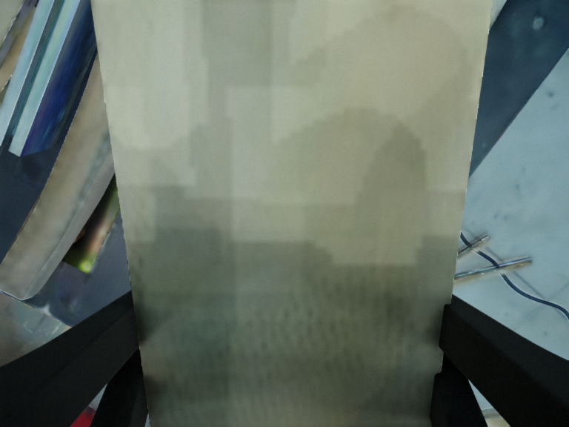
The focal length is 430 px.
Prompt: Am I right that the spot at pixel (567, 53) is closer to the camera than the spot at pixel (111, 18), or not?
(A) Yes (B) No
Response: B

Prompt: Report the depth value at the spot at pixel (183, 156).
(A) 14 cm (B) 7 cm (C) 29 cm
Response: B

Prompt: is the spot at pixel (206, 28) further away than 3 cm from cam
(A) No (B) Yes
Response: B

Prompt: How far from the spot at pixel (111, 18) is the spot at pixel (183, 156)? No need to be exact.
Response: 2 cm

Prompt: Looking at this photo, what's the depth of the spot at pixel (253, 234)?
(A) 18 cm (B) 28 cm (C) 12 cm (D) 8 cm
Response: D

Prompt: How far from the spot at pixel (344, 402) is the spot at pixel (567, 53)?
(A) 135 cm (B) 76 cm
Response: A

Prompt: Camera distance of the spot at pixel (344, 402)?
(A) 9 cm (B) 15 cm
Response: A

